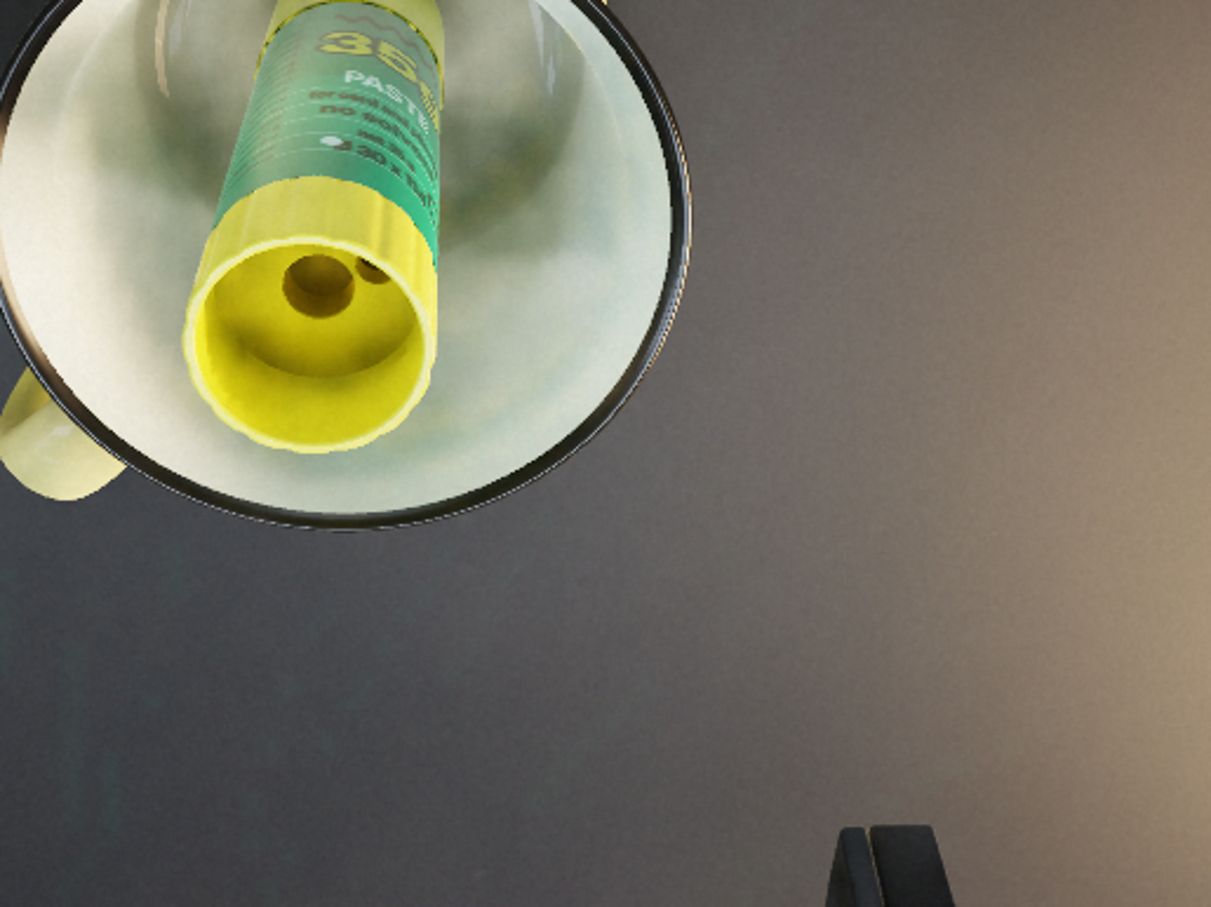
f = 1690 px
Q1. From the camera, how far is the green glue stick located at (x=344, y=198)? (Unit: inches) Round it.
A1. 8 in.

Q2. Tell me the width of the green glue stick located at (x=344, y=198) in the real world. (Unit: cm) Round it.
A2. 3 cm.

